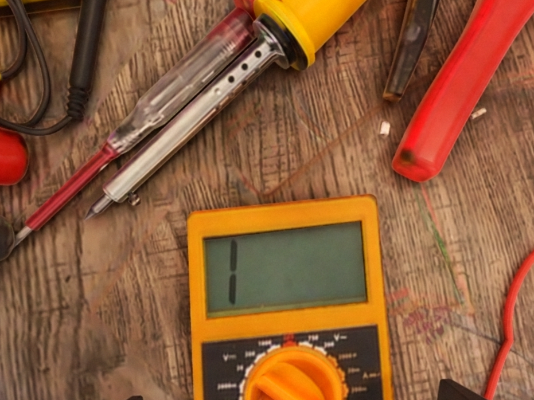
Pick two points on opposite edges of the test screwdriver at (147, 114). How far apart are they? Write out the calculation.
Actual size ≈ 13.3 cm
Edge pixels: (14, 241), (251, 17)
Size in pixels = √((251 - 14)² + (241 - 17)²) = 326 px
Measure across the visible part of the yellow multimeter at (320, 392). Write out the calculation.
Actual size ≈ 6.9 cm
Edge pixels: (193, 397), (393, 390)
Size in pixels = √((393 - 193)² + (397 - 390)²) = 200 px
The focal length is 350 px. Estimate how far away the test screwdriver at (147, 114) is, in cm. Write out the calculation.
Depth = focal length · actual size / size in pixels = 350 · 13.3 / 326 = 14.3 cm
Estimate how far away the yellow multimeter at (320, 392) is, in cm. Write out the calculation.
Depth = focal length · actual size / size in pixels = 350 · 6.9 / 200 = 12.1 cm
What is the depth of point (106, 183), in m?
0.14
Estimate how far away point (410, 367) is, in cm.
14.5
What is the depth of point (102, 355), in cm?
14.6
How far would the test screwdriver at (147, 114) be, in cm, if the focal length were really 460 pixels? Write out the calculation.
Depth = focal length · actual size / size in pixels = 460 · 13.3 / 326 = 18.8 cm
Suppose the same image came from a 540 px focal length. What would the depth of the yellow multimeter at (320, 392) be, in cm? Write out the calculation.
Depth = focal length · actual size / size in pixels = 540 · 6.9 / 200 = 18.6 cm
